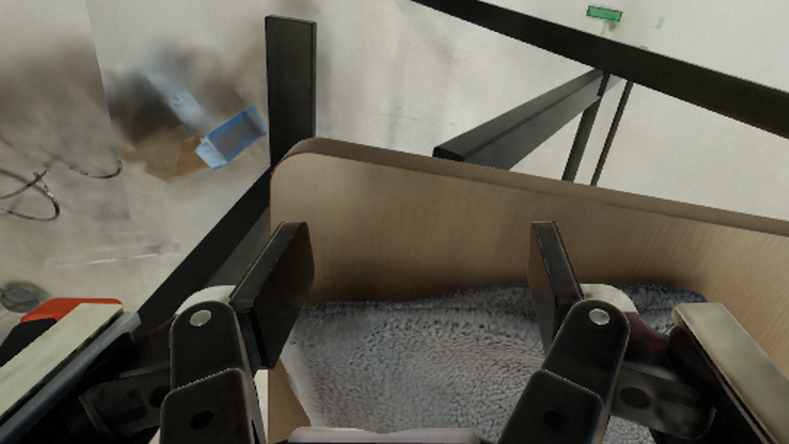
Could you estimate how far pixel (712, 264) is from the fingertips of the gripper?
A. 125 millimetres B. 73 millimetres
A.
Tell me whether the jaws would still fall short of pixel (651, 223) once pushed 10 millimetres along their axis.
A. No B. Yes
B.
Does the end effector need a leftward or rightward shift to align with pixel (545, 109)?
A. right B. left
A.
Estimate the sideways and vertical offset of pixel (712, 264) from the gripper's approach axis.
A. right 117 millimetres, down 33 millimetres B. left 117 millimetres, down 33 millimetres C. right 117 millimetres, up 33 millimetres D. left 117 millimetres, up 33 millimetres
A.
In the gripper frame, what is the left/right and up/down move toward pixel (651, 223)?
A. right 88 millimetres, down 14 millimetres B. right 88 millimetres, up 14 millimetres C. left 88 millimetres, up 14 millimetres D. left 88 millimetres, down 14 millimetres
A.
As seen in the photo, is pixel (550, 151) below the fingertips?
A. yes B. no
B.
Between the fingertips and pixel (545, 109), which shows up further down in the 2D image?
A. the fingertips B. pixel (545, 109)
A.
